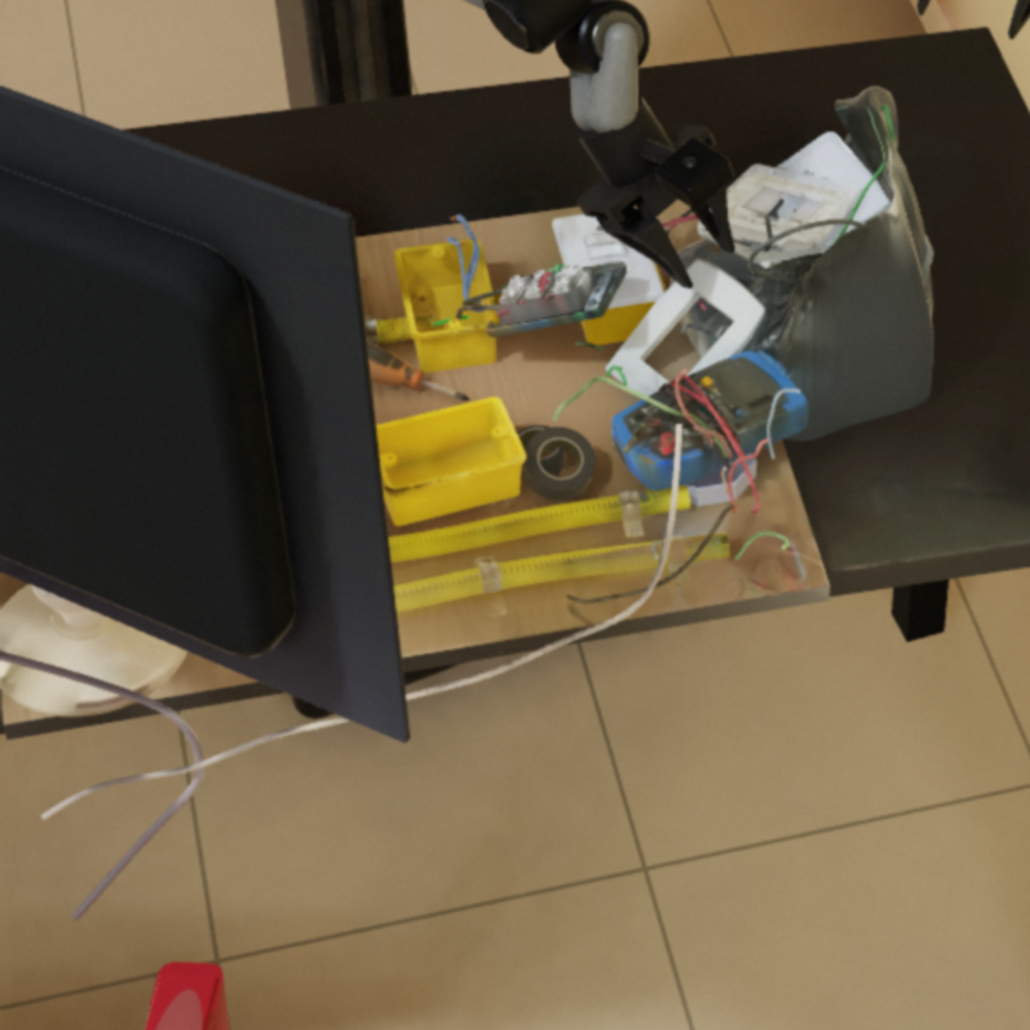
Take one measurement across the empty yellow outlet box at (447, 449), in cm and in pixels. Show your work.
Real span ≈ 7.7 cm
Edge pixels: (438, 410), (463, 509)
Span in the image = √((463 - 438)² + (509 - 410)²) = 102 px
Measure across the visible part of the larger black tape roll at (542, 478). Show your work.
Real span ≈ 5.6 cm
Edge pixels: (547, 497), (570, 428)
Span in the image = √((570 - 547)² + (497 - 428)²) = 73 px
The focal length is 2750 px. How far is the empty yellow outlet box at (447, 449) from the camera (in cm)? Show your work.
Distance from the camera = focal length · real span / span in the image = 2750 · 7.7 / 102 = 207.6 cm
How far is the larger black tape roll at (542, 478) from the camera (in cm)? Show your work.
Distance from the camera = focal length · real span / span in the image = 2750 · 5.6 / 73 = 211.0 cm
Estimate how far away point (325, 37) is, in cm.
265.7
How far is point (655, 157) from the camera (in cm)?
203.9
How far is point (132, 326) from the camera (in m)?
1.479
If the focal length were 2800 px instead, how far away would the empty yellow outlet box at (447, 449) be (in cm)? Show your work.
Distance from the camera = focal length · real span / span in the image = 2800 · 7.7 / 102 = 211.4 cm
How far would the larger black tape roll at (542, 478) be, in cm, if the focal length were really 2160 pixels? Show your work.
Distance from the camera = focal length · real span / span in the image = 2160 · 5.6 / 73 = 165.7 cm
